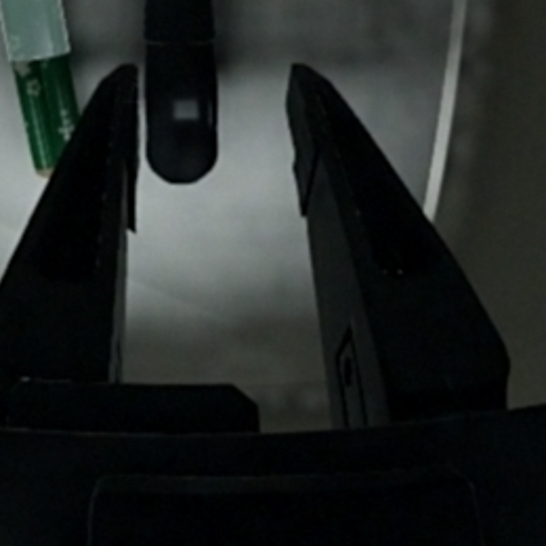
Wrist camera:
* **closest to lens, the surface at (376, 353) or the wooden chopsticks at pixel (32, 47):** the surface at (376, 353)
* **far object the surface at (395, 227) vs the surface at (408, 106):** the surface at (408, 106)
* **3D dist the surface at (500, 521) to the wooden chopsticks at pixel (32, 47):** 13.2cm
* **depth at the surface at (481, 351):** 7.3cm
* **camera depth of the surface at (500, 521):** 5.0cm
